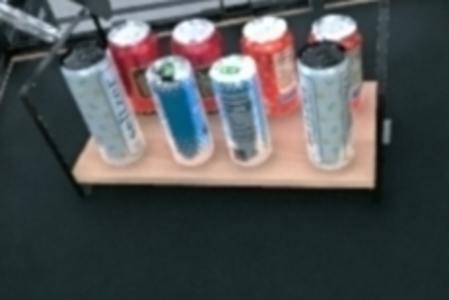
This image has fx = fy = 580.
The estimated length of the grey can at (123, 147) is 6.3in.
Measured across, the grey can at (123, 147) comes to 2.3in.
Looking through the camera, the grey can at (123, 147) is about 29.1in away.
